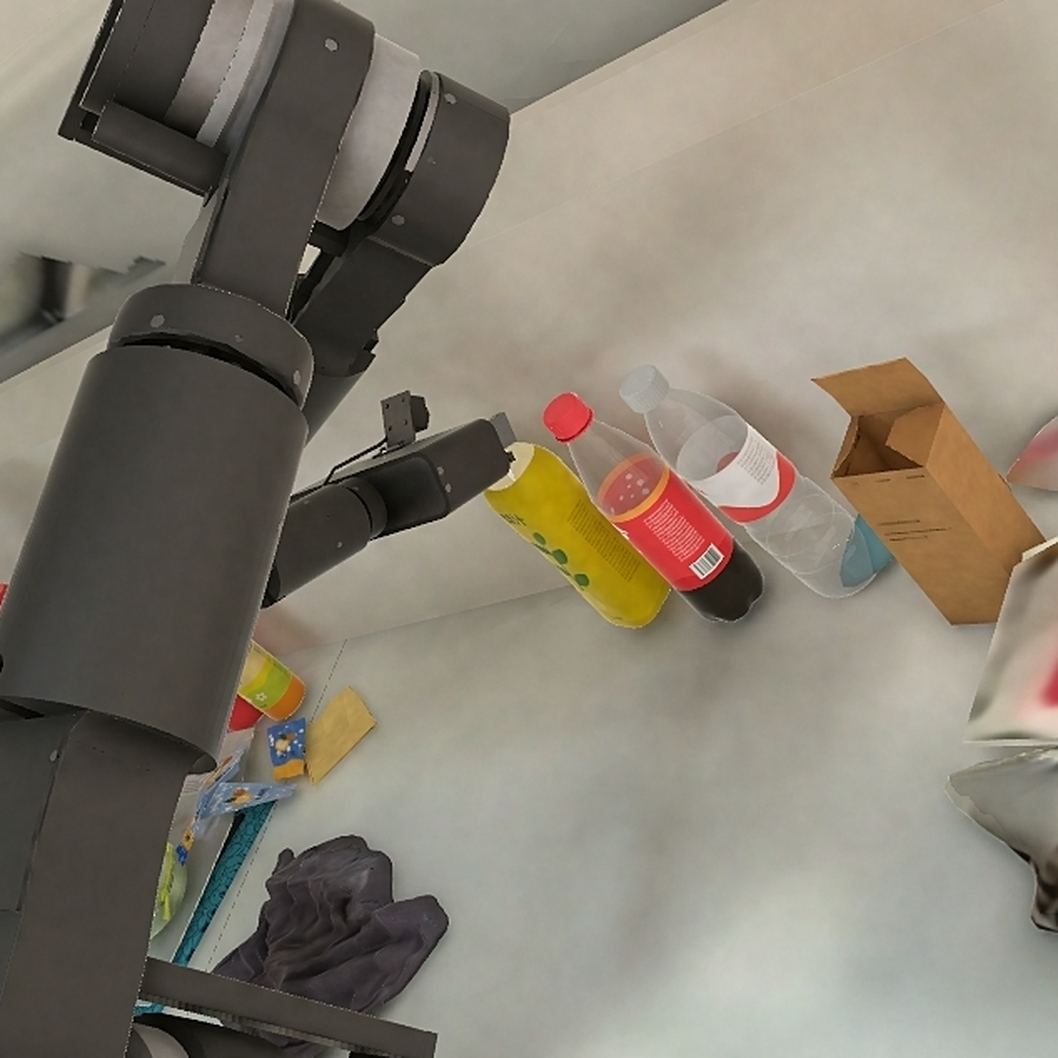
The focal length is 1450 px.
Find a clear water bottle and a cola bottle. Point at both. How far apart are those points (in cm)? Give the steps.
Clear water bottle: at (703, 424), depth ≈ 96.4 cm
Cola bottle: at (631, 494), depth ≈ 101.6 cm
Difference in the image plane ≈ 6.5 cm
Depth difference = 101.6 - 96.4 = 5.2 cm
Total distance = sqrt(difference in the image plane^2 + depth difference^2) = sqrt(6.5^2 + 5.2^2) = 8.3 cm
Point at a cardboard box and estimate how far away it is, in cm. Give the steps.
Position in the image: (893, 414)
Opposite edges: (869, 526), (977, 445)
Span in pixels = sqrt((977 - 869)^2 + (526 - 445)^2) = 135 px
Physical span ≈ 8.2 cm
Depth = focal length * physical span / span in pixels = 1450 * 8.2 / 135 = 88.1 cm
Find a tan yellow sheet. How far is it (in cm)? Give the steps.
Position in the image: (319, 756)
Opposite edges: (305, 760), (363, 702)
Span in pixels = sqrt((363 - 305)^2 + (760 - 702)^2) = 82 px
Physical span ≈ 7.6 cm
Depth = focal length * physical span / span in pixels = 1450 * 7.6 / 82 = 134.4 cm
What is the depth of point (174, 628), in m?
0.456
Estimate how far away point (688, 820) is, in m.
0.998
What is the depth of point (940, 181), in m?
0.844
